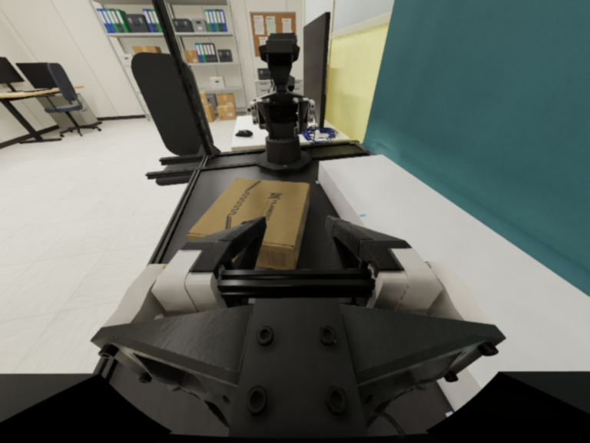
Straight-line distance, the desk monitor seen at (314, 37) to point (406, 314)?
1) 268.7 centimetres 2) 139.5 centimetres 3) 517.4 centimetres 4) 72.5 centimetres
2
How far does point (418, 218) lie from the point of view of this shot?
1) 34.8 centimetres 2) 21.8 centimetres
1
What is the distance between the camera and the desk monitor seen at (314, 37)?
1) 33.0 centimetres 2) 99.1 centimetres 3) 171.7 centimetres 4) 57.2 centimetres
2
Compute the depth difference, point (276, 164) minus point (96, 341).
1) 18.4 centimetres 2) 104.5 centimetres 3) 58.5 centimetres 4) 32.8 centimetres
3
